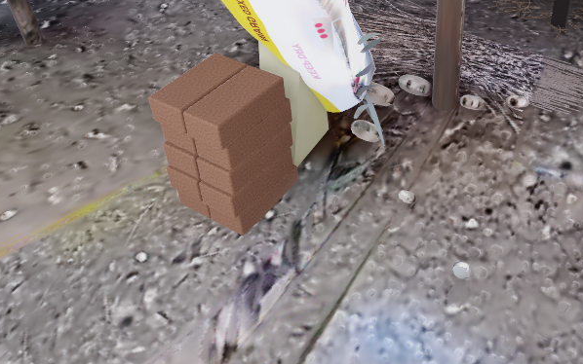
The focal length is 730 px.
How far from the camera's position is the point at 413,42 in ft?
7.082

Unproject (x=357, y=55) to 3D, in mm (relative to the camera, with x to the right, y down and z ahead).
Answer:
(159, -305, 1755)

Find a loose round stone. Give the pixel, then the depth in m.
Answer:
[406, 83], 1.974 m

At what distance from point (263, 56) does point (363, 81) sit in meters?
0.258

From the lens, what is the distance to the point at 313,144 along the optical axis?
1960 millimetres

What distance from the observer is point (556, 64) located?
2.015 metres

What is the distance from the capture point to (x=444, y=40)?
183.9cm

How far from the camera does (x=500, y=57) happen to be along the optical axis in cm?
206.4

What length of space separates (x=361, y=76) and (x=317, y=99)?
0.158 meters

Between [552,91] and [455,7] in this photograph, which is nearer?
[455,7]

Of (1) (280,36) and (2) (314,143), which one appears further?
(2) (314,143)

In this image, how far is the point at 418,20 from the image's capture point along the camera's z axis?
227.8cm

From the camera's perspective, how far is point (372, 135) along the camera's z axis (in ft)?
6.260

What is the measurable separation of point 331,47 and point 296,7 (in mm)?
126

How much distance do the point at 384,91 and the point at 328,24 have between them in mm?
364

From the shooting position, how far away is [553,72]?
1.995 metres

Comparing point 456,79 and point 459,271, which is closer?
point 459,271

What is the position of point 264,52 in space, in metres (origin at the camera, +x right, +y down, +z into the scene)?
(-0.067, -0.326, 1.832)
